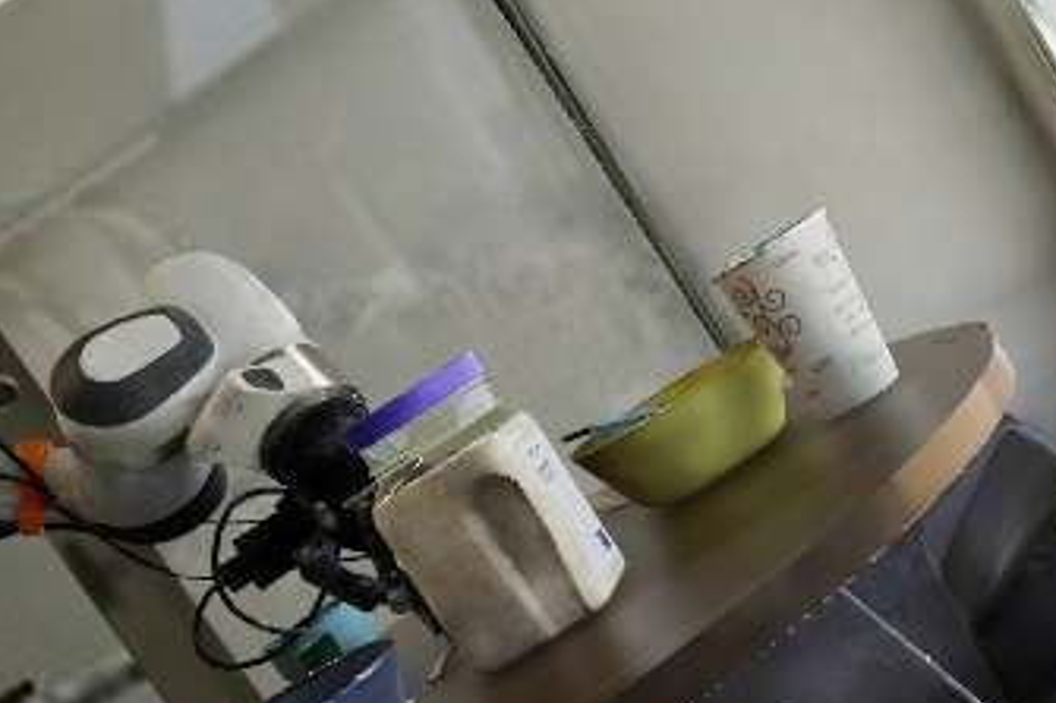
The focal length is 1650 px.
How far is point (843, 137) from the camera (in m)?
2.545
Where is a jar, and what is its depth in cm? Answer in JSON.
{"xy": [537, 531], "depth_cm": 96.5}
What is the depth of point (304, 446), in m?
1.115
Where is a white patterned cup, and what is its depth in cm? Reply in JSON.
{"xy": [802, 304], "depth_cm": 108.4}
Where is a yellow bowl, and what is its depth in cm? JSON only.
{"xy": [701, 436], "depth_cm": 113.6}
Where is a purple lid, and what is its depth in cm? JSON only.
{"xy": [376, 427], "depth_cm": 95.4}
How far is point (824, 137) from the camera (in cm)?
254.6
